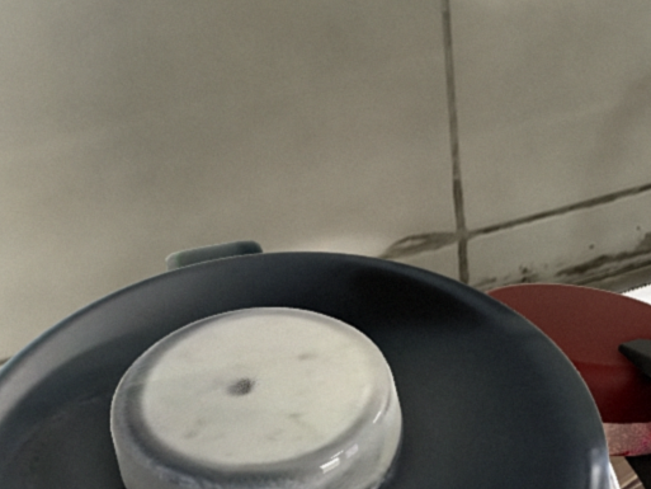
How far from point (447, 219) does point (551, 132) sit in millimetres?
90

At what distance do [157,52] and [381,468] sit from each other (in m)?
0.503

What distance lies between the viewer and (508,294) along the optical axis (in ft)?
1.925

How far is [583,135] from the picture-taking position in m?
0.819

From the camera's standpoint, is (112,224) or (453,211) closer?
(112,224)

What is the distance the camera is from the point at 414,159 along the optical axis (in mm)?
787

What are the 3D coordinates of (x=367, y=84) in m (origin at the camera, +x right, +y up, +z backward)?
(0.026, 0.098, -0.751)

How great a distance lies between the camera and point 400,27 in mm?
740

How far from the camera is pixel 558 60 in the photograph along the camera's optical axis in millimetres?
786

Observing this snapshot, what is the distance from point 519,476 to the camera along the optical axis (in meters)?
0.234

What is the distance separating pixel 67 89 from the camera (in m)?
0.696

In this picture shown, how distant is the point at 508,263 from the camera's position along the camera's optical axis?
85.0cm

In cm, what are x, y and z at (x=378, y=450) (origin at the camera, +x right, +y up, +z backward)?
(1.0, -3.8, -23.1)

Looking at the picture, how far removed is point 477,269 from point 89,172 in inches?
10.85

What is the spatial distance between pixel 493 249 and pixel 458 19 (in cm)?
17.1
